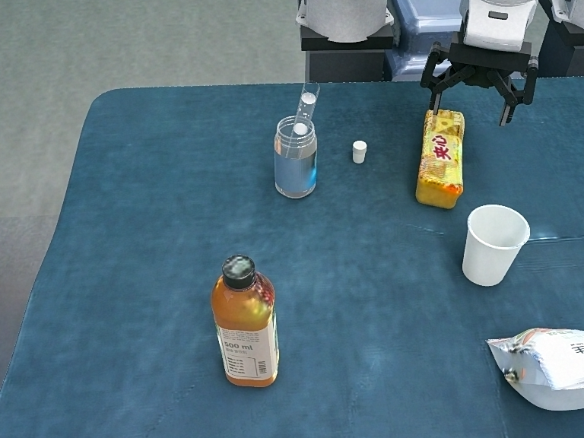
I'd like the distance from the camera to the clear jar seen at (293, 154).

approximately 87.0 cm

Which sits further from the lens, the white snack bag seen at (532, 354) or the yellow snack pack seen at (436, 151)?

the yellow snack pack

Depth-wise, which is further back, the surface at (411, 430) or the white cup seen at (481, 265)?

the white cup seen at (481, 265)

